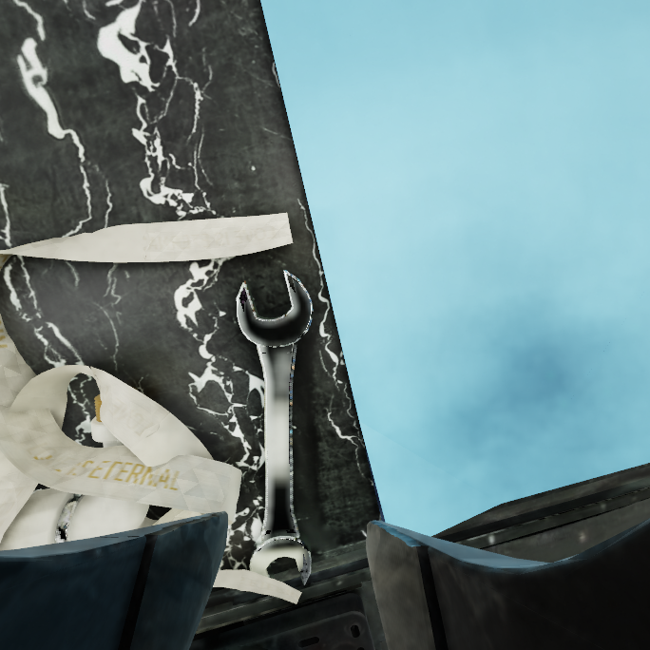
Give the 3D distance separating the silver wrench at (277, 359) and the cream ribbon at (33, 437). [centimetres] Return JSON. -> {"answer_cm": 14.1}
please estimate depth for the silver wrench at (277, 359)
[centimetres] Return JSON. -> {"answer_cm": 15.4}
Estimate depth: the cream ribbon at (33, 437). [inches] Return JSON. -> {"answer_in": 5.1}
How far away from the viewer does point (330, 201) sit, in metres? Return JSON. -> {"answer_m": 0.140}
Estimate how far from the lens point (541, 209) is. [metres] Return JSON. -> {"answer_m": 0.155}
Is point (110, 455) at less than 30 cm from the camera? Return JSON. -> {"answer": true}
